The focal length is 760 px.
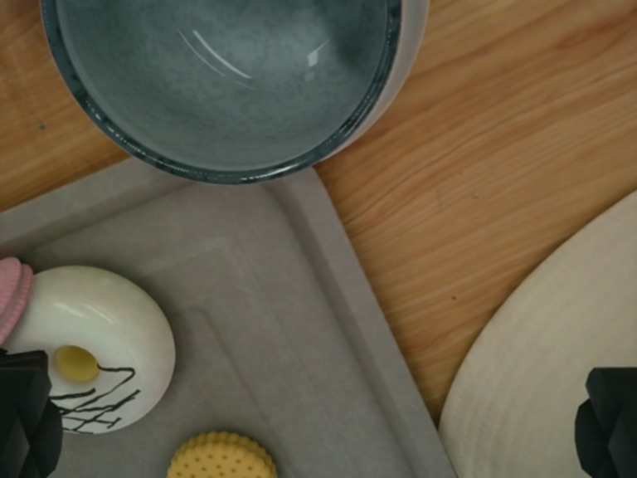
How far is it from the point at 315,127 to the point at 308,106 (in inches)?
0.56

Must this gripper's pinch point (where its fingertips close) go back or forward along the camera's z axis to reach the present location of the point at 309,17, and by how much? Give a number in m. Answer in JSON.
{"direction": "forward", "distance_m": 0.130}

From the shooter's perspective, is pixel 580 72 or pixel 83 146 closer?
pixel 580 72

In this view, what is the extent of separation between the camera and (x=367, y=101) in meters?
0.171

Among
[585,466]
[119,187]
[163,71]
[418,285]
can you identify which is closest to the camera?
[585,466]

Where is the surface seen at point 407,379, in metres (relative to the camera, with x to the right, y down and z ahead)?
(0.035, 0.055, 0.297)

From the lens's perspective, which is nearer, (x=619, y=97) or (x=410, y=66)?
(x=410, y=66)

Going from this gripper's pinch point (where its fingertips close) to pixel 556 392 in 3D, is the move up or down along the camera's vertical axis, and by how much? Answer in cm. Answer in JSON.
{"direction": "down", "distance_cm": 3.5}

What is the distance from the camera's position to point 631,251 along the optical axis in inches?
10.55

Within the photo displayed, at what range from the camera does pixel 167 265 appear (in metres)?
0.292

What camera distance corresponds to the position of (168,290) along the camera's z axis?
297 millimetres

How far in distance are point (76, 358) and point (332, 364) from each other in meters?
0.101

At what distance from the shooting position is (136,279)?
29.6 cm

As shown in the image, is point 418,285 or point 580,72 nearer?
point 580,72

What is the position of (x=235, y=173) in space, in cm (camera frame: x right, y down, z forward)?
(-2.0, -1.6, 18.1)

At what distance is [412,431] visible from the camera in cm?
30.7

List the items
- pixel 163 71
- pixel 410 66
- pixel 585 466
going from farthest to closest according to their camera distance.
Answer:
pixel 163 71 → pixel 410 66 → pixel 585 466

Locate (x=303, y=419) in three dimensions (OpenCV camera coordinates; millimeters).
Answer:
(-6, 76, 320)

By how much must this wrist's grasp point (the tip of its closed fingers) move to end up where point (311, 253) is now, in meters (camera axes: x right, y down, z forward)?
(-0.003, -0.017, 0.170)

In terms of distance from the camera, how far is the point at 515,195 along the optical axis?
0.903ft

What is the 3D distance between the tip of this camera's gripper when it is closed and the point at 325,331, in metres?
0.189

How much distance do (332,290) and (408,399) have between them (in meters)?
0.055

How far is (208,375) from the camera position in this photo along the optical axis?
1.030ft

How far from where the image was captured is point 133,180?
0.268m

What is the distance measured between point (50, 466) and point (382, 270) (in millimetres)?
192

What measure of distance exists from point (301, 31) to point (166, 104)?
50 millimetres
